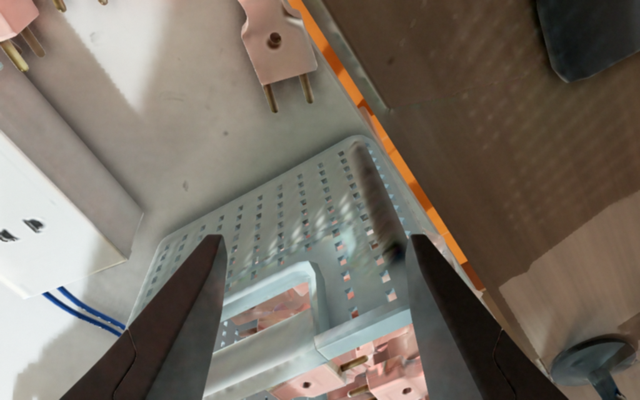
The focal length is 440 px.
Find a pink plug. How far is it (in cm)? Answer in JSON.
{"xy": [267, 31], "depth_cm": 20.2}
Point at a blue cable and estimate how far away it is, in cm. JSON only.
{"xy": [114, 332], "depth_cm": 31.8}
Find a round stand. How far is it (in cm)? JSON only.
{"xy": [595, 357], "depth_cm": 45.1}
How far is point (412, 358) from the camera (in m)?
0.281
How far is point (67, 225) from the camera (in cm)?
22.1
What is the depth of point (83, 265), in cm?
23.8
